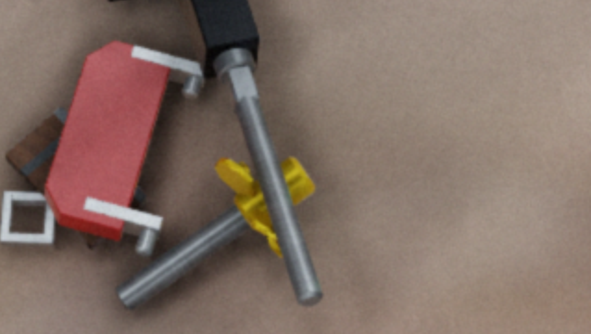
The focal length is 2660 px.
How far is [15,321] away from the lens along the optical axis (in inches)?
36.39

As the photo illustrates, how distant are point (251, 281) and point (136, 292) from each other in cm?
4.2

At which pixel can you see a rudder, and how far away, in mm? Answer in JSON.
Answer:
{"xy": [84, 166], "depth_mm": 924}

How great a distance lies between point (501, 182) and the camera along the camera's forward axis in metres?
0.944

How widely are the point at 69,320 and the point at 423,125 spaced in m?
0.144

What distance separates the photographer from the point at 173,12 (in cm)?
96.4

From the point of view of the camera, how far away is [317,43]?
96.1 cm

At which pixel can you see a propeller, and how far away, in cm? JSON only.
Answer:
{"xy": [210, 234], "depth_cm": 91.7}

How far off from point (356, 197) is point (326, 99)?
0.039m

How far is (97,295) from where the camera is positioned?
928 mm

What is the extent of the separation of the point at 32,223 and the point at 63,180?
0.025 meters

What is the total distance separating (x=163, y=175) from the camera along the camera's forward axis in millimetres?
943

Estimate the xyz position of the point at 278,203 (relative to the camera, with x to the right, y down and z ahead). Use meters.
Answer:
(-0.006, 0.012, 0.899)

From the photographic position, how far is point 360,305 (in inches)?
36.55

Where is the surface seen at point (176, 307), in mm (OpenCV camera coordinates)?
(-41, 49, 927)

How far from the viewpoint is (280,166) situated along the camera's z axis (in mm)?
910
